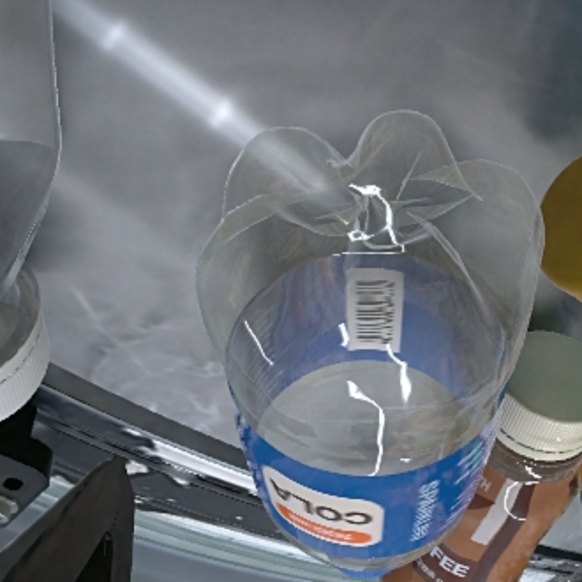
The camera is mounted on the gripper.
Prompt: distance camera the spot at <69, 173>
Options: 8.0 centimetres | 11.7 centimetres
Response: 11.7 centimetres

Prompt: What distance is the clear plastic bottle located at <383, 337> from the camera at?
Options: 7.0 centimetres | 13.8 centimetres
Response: 7.0 centimetres

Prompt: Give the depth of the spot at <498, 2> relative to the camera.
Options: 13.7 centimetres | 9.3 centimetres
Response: 9.3 centimetres

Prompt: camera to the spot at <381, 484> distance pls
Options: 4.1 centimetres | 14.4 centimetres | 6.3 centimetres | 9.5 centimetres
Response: 9.5 centimetres

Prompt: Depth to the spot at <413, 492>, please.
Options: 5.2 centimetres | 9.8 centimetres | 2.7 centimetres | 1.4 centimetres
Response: 9.8 centimetres

